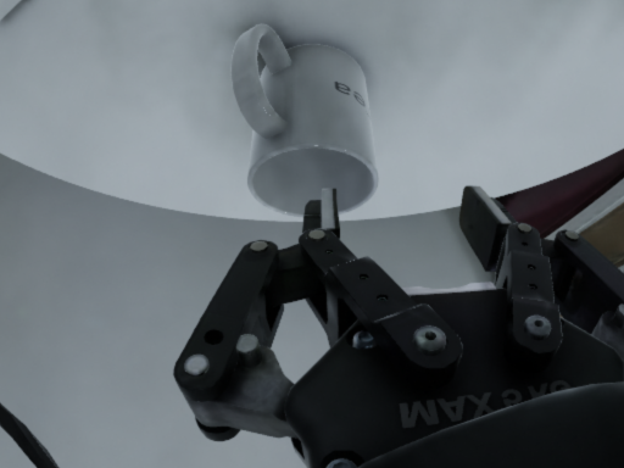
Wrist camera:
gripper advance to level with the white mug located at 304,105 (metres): 0.066
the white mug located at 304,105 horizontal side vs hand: left
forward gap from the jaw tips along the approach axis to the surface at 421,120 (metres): 0.167
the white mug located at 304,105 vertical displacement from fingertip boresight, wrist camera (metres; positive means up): 0.029
